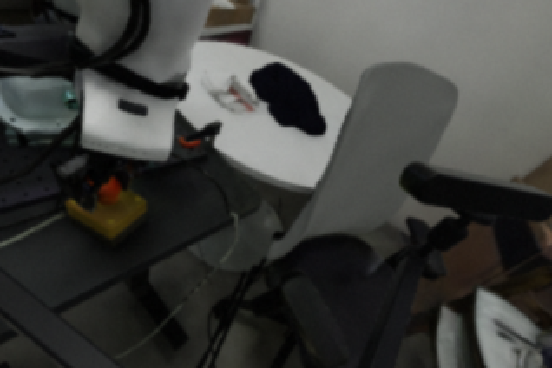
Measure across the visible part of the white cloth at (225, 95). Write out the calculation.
True span ≈ 11.3 cm
Edge pixels: (217, 104), (242, 79)
Span in pixels = sqrt((242 - 217)^2 + (104 - 79)^2) = 35 px
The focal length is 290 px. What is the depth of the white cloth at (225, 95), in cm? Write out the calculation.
Depth = focal length * true span / span in pixels = 290 * 11.3 / 35 = 93.6 cm
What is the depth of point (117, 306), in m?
1.118
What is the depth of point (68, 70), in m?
0.211
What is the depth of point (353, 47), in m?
1.497
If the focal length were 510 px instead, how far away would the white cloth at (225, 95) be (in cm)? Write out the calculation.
Depth = focal length * true span / span in pixels = 510 * 11.3 / 35 = 164.7 cm
